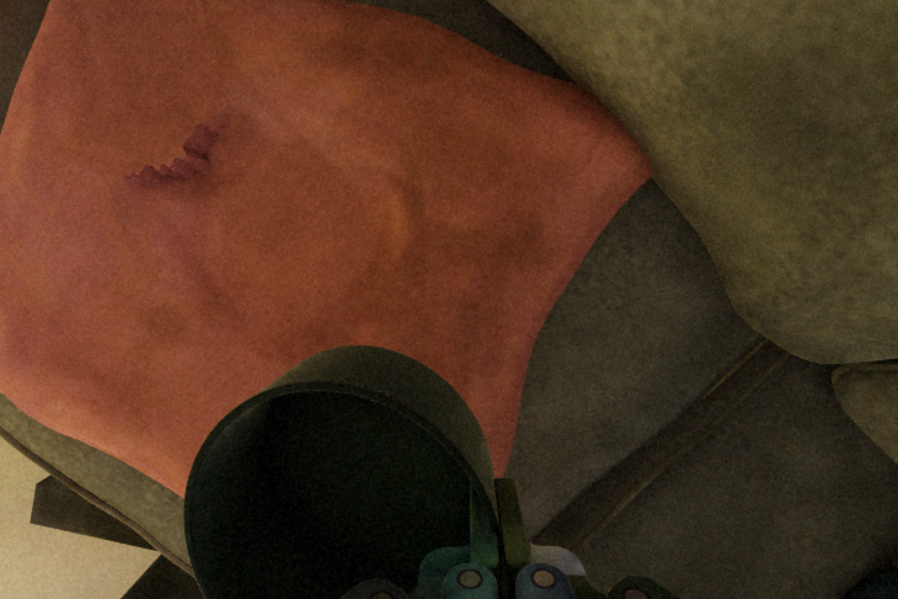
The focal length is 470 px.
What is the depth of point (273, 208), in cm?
29.4
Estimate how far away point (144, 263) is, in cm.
28.0
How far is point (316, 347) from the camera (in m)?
0.289
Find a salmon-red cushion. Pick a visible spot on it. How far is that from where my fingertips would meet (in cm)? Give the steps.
Where the fingertips would meet: pixel (492, 507), depth ≈ 14.8 cm
Salmon-red cushion: pixel (242, 118), depth ≈ 28.2 cm
Ahead = object depth - fingertip depth = 28.2 - 14.8 = 13.4 cm
Right of the fingertips ≈ -14.1 cm
Down from the fingertips ≈ -16.4 cm
Total distance = √(ahead² + right² + down²) = √(13.4² + (-14.1)² + (-16.4)²) = 25.4 cm
